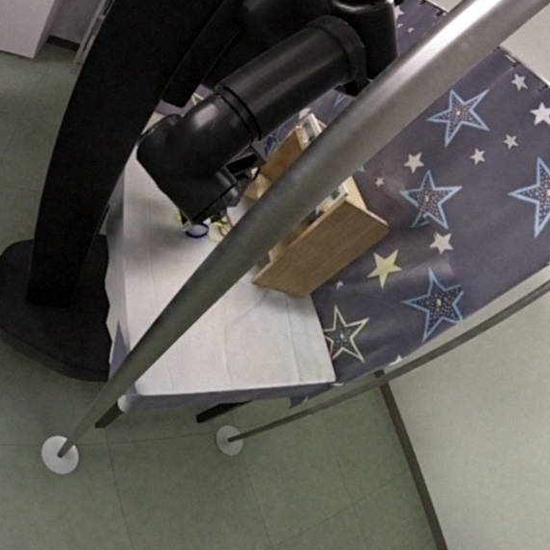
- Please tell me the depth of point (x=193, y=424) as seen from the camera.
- ~1.364 metres.
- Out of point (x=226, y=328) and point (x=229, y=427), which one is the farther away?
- Point (x=229, y=427).
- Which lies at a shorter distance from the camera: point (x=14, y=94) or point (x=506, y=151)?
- Point (x=506, y=151).
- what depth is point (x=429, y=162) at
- ~0.813 metres.
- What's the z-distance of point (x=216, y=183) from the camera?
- ~0.370 metres.
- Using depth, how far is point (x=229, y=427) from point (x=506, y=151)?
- ~1.490 metres.
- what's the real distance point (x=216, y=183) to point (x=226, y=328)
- ~0.514 metres.
